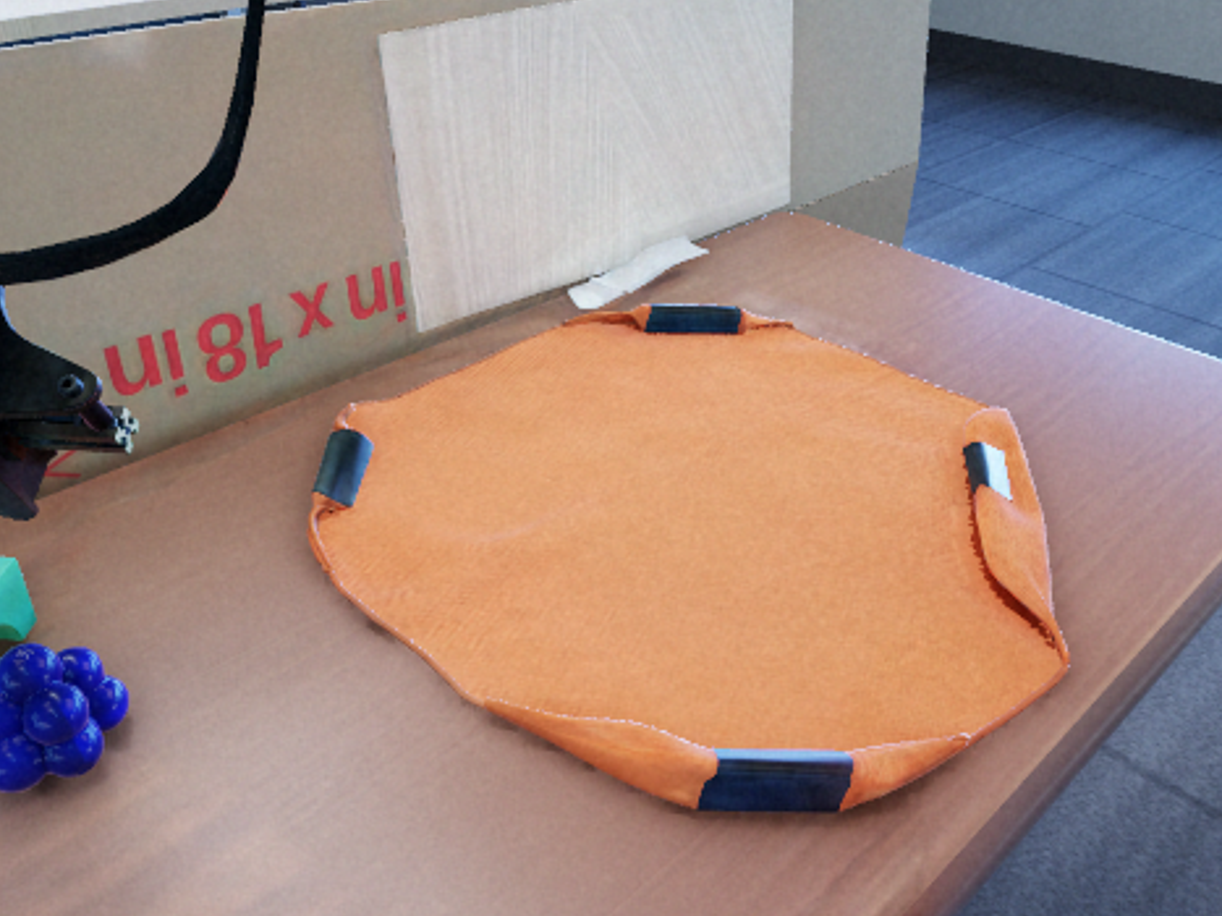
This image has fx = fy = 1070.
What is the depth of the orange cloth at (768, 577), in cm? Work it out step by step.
Real size ≈ 30.6 cm
Edges: (348, 408), (1048, 690)
Size in the image = √((1048 − 348)² + (690 − 408)²) = 755 px
Depth = focal length × real size ÷ size in the image = 1070 × 30.6 ÷ 755 = 43.4 cm
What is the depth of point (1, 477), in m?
0.292
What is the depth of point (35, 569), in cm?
40.0
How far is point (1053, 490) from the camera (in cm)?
45.1
